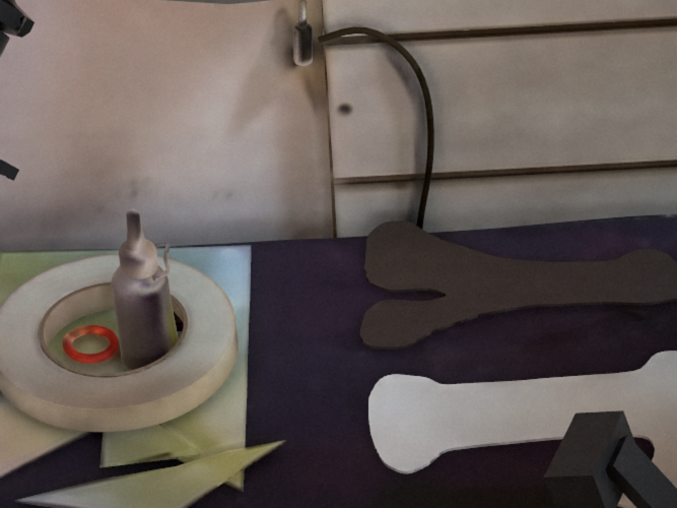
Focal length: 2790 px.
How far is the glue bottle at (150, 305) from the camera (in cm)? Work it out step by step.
Real size ≈ 3.2 cm
Edge pixels: (114, 309), (171, 304)
Size in pixels = √((171 − 114)² + (309 − 304)²) = 57 px
Distance = focal length × real size ÷ size in pixels = 2790 × 3.2 ÷ 57 = 156.6 cm
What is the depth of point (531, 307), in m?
1.619
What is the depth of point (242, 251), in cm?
166.7
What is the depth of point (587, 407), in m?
1.546
